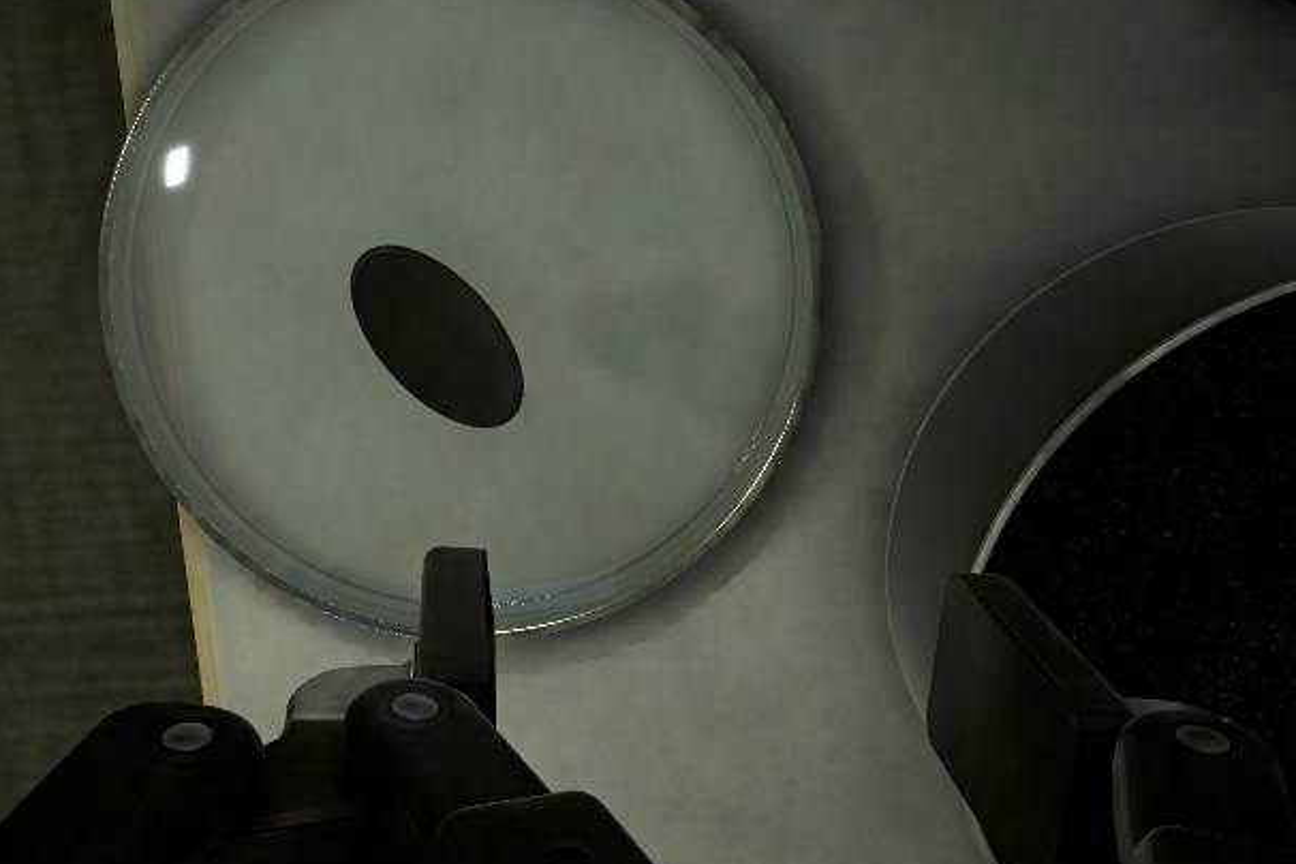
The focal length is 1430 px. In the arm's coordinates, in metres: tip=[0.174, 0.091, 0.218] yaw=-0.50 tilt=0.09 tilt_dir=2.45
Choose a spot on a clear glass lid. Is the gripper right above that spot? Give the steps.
Clear glass lid: pixel (597, 311)
Spot straight below the gripper: (643, 256)
Gap right in the picture: about -0.012 m
Gap up in the picture: about -0.017 m
Picture right, in the arm's axes = (cos(yaw), sin(yaw)) = (cos(-0.50), sin(-0.50)) = (0.878, -0.479)
Picture up, in the arm's axes = (-sin(yaw), cos(yaw)) = (0.479, 0.878)
Move = gap right * picture right + gap up * picture up = -0.012 * (0.878, -0.479) + (-0.017) * (0.479, 0.878) = (-0.019, -0.009) m
Goal = tip + move = (0.174, 0.091) + (-0.019, -0.009) = (0.155, 0.082) m
Length of the move = sqrt((-0.019)^2 + (-0.009)^2) = 0.021 m
Lined up (within 0.02 m)? 0.021 >= 0.02, so no
